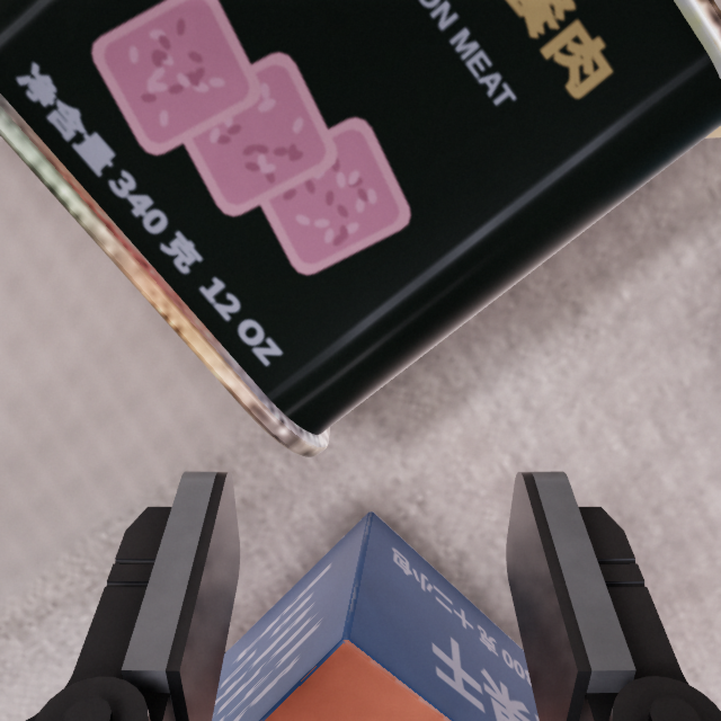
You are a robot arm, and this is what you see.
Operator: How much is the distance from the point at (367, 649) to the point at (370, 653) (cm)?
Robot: 0.1 centimeters.
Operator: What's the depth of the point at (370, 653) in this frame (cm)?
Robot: 13.8 centimeters.
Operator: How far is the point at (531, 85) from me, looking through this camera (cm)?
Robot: 11.7 centimeters.
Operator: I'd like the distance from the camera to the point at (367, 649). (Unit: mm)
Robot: 139 millimeters.
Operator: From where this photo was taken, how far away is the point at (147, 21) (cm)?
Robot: 11.4 centimeters.
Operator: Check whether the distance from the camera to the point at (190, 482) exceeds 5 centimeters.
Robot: Yes.
